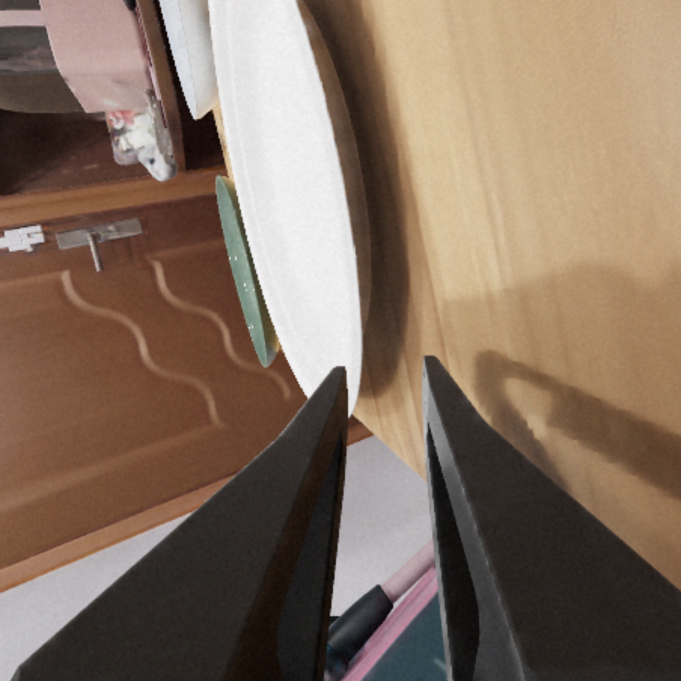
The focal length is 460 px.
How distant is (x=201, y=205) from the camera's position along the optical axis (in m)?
1.38

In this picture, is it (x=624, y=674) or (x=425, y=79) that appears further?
(x=425, y=79)

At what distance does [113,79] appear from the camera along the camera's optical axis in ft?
2.94

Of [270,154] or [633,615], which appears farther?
[270,154]

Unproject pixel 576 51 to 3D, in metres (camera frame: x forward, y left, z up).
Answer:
(0.058, -0.036, 0.044)

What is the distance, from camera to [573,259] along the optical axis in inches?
2.90

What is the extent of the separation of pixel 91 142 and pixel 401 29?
1.43 meters

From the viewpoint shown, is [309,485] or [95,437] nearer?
[309,485]

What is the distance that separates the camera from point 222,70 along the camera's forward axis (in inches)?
10.31

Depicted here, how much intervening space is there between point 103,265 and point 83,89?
20.56 inches

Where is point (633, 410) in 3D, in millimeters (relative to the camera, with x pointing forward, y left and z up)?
(73, -49, -11)

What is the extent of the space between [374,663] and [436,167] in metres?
0.49

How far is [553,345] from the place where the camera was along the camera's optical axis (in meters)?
0.09

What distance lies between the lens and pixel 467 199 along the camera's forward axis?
0.319 ft

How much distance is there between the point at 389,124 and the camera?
121 mm

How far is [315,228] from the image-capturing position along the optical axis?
0.23 meters

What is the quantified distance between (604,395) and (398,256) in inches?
3.14
